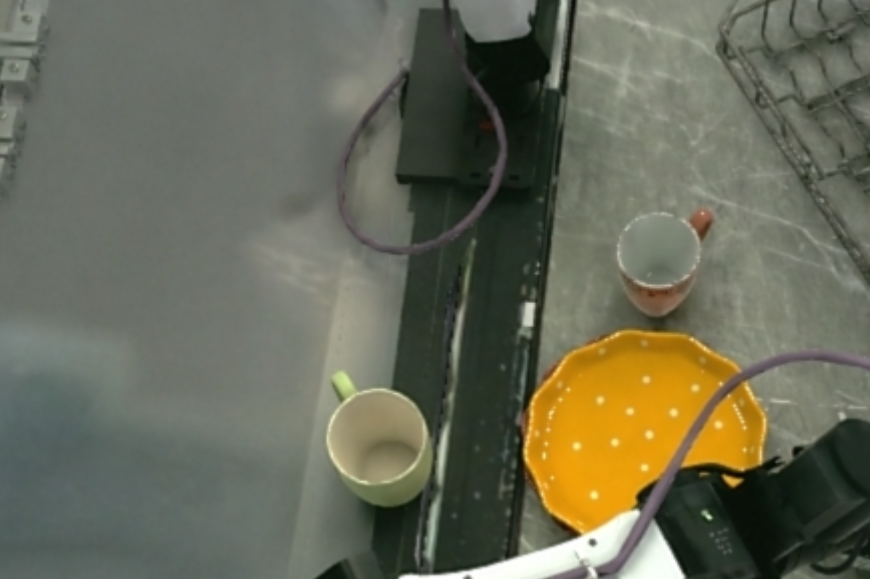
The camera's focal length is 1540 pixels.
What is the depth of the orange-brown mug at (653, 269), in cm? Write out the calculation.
True size ≈ 8.5 cm
Edge pixels: (641, 310), (670, 214)
Size in the image = √((670 − 641)² + (310 − 214)²) = 100 px
Depth = focal length × true size ÷ size in the image = 1540 × 8.5 ÷ 100 = 130.9 cm
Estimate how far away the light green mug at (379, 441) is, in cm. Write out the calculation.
True size ≈ 9.7 cm
Edge pixels: (375, 504), (384, 388)
Size in the image = √((384 − 375)² + (504 − 388)²) = 116 px
Depth = focal length × true size ÷ size in the image = 1540 × 9.7 ÷ 116 = 128.8 cm
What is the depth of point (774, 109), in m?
1.29
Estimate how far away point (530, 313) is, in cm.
136.6
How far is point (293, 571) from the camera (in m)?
1.31
